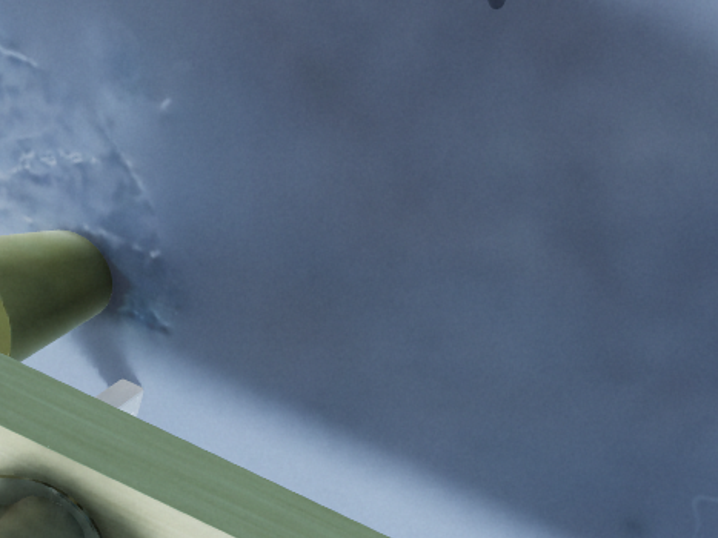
**Question:** quick q: pixel (73, 326) farther from cam than pixel (17, 291)?
[a] No [b] Yes
**Answer:** [b]

**Question:** quick q: pixel (42, 331) farther from cam than pixel (46, 529)?
[a] Yes [b] No
**Answer:** [a]

**Question:** quick q: pixel (45, 303) farther from cam than pixel (3, 512)?
[a] No [b] Yes
**Answer:** [b]

**Question:** How far away does pixel (88, 475) sit from the point where this was shot?
[a] 0.287 meters [b] 0.492 meters
**Answer:** [a]

**Question:** What is the direct line distance between pixel (3, 512) and pixel (46, 529)?
[a] 0.055 meters [b] 0.187 meters [c] 0.030 meters [d] 0.101 meters
**Answer:** [c]

